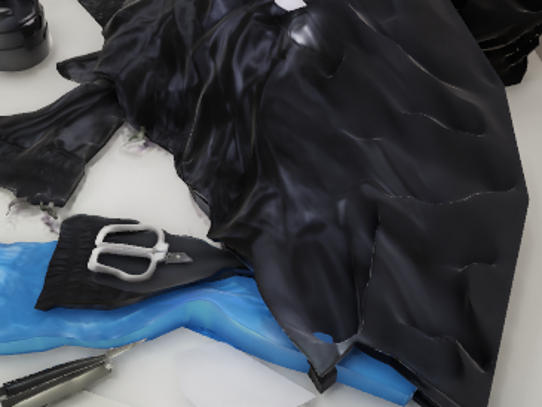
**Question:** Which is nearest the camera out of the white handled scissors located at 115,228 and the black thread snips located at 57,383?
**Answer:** black thread snips

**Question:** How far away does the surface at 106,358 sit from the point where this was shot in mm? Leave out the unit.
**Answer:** 523

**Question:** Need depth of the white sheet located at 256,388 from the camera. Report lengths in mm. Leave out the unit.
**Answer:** 531

